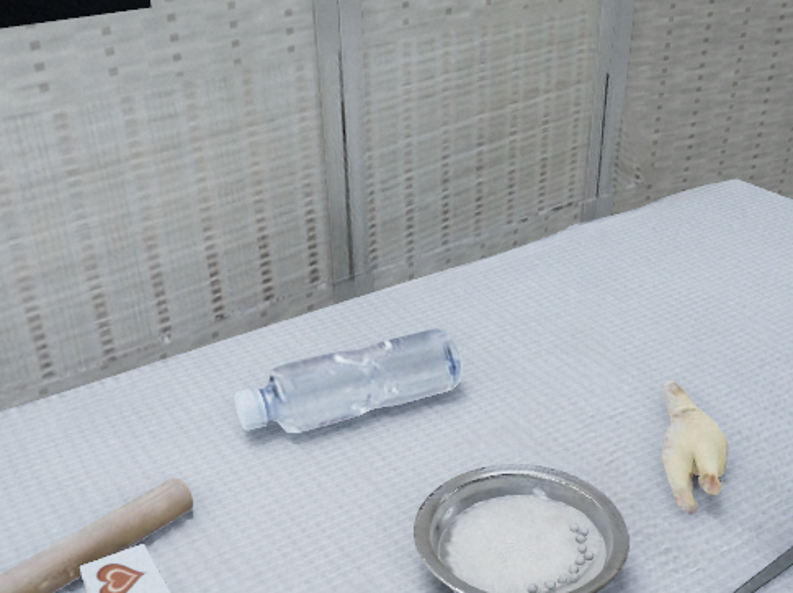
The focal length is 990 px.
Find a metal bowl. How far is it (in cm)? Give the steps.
Pixel: (494, 476)
Opposite edges: (415, 542), (629, 542)
Size in the image = 629 - 415 = 214 px
Real size ~ 13.5 cm
Distance = focal length * real size / size in the image = 990 * 13.5 / 214 = 62.5 cm
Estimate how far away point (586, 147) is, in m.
1.378
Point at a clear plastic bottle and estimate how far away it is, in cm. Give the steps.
Pixel: (324, 376)
Opposite edges: (264, 405), (459, 354)
Size in the image = sqrt((459 - 264)**2 + (405 - 354)**2) = 202 px
Real size ~ 16.1 cm
Distance = focal length * real size / size in the image = 990 * 16.1 / 202 = 78.9 cm
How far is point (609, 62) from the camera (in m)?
1.326
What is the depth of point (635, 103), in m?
1.385
